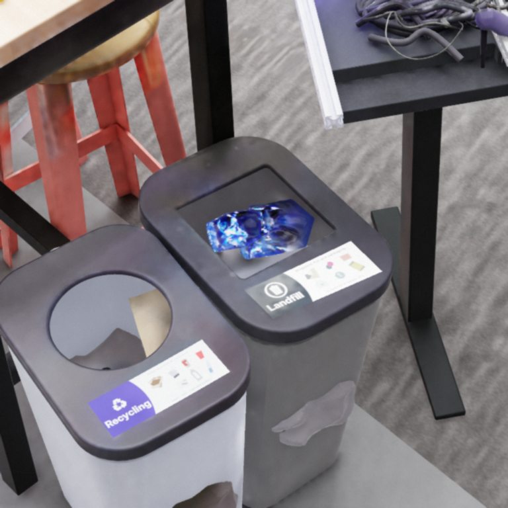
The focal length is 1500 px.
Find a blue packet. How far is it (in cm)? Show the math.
Position in the image: (267, 221)
Opposite edges: (208, 239), (313, 221)
Size in the image = √((313 - 208)² + (239 - 221)²) = 107 px
True size ≈ 18.3 cm
Depth = focal length · true size / size in the image = 1500 · 18.3 / 107 = 256.5 cm
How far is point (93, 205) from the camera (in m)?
3.236
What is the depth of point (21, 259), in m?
3.141
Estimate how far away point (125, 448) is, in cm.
216.0
